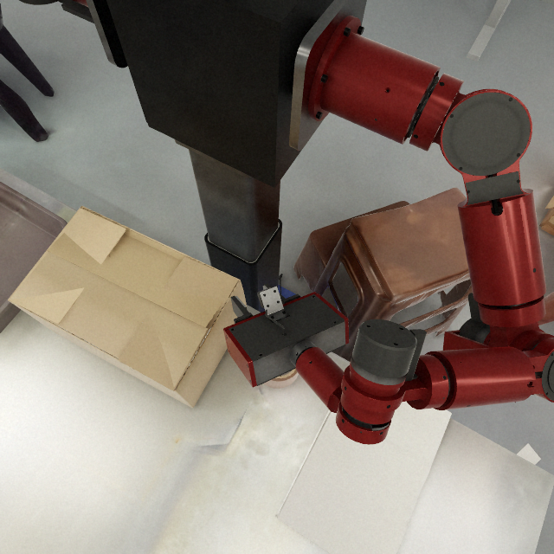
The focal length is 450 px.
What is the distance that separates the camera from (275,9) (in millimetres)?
524

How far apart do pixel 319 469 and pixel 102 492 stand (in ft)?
1.446

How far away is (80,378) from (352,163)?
5.744 ft

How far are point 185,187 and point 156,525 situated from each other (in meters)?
1.646

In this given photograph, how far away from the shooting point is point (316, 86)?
1.947ft

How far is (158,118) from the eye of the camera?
31.98 inches

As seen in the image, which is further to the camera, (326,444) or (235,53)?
(326,444)

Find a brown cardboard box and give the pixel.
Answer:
(114,270)

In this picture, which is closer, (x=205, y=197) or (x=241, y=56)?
(x=241, y=56)

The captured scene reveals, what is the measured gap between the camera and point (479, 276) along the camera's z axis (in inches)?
22.17

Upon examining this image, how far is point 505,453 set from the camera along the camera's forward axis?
0.945 metres

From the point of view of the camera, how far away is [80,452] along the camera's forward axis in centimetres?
92.7

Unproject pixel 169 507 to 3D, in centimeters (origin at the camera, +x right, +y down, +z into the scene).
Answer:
(-21.4, 45.9, 88.8)

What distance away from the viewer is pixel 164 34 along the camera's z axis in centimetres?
62.8

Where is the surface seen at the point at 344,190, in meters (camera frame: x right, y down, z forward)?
(0.335, -0.435, 2.230)

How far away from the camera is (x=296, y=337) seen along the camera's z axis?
22.68 inches

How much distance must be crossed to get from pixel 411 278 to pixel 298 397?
1.785 ft

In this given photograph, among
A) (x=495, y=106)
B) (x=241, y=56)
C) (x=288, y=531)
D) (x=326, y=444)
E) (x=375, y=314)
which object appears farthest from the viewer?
(x=375, y=314)
